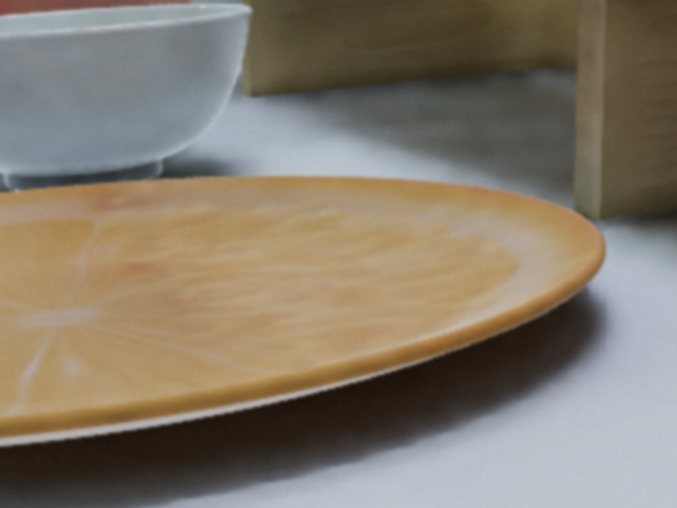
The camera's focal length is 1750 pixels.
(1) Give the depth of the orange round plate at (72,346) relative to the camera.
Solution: Around 31.4 centimeters.
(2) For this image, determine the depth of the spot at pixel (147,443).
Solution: That's 26.8 centimeters.
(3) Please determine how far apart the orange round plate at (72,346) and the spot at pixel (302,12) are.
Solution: They're about 45.0 centimeters apart.
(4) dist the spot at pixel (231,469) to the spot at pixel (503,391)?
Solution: Estimated: 5.1 centimeters.
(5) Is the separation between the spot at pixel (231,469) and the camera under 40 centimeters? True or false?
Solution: True
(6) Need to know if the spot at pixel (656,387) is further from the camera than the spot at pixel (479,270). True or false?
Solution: False
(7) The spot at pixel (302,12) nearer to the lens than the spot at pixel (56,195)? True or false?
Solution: False
